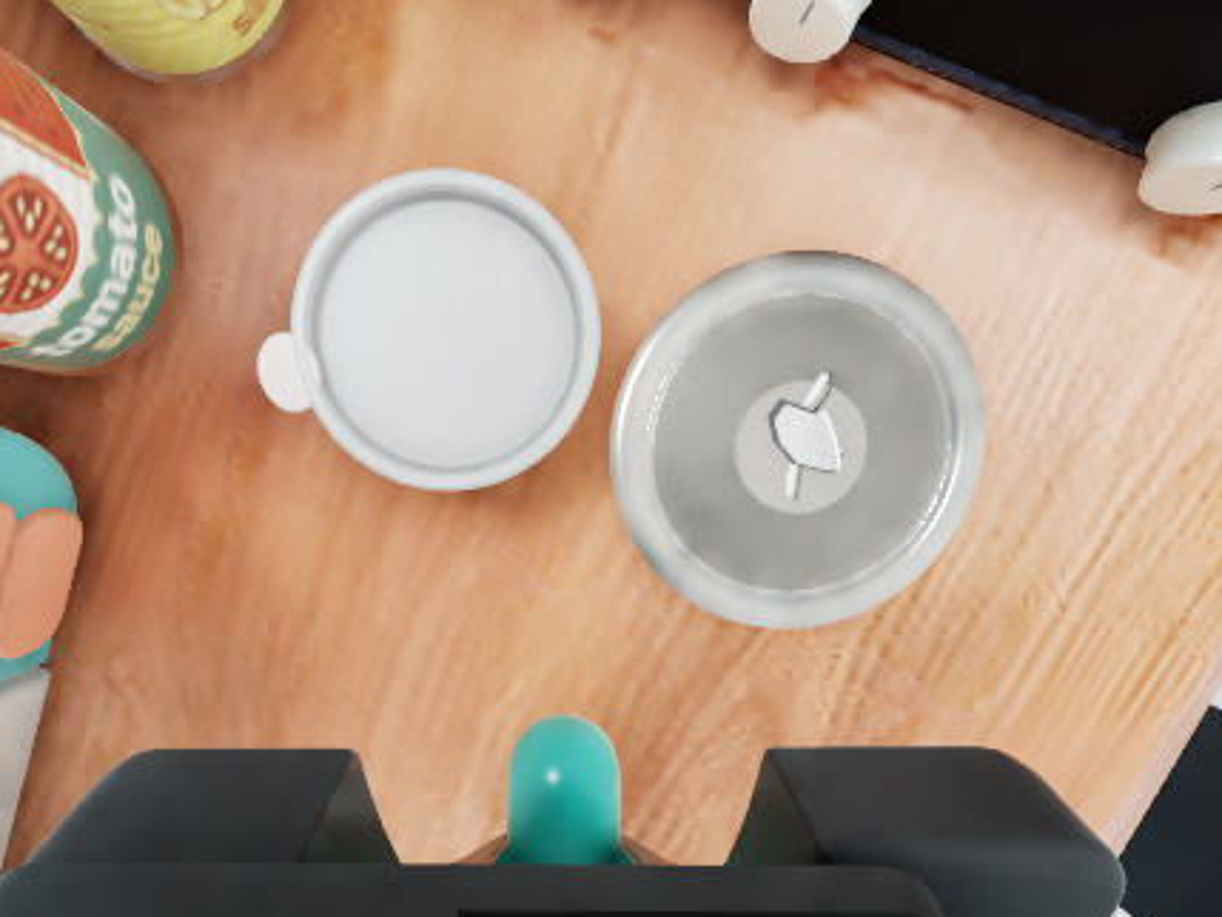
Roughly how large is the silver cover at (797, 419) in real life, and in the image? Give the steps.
Real size ≈ 10.2 cm
Endpoints: (797, 251), (797, 628)
Size in the image = 628 − 251 = 377 px
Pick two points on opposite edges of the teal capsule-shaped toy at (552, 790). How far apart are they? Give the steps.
Real size ≈ 2.4 cm
Endpoints: (507, 790), (620, 790)
Size in the image = 620 − 507 = 113 px
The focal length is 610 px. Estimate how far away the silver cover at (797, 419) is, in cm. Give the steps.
Depth = focal length × real size ÷ size in the image = 610 × 10.2 ÷ 377 = 16.5 cm
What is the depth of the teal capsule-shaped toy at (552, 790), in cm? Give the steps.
Depth = focal length × real size ÷ size in the image = 610 × 2.4 ÷ 113 = 13.0 cm
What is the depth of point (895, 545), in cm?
17.2
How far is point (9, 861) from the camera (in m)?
0.19
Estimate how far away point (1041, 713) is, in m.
0.18
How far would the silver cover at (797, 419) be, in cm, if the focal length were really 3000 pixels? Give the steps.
Depth = focal length × real size ÷ size in the image = 3000 × 10.2 ÷ 377 = 81.2 cm
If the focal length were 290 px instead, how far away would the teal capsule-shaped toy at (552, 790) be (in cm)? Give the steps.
Depth = focal length × real size ÷ size in the image = 290 × 2.4 ÷ 113 = 6.2 cm
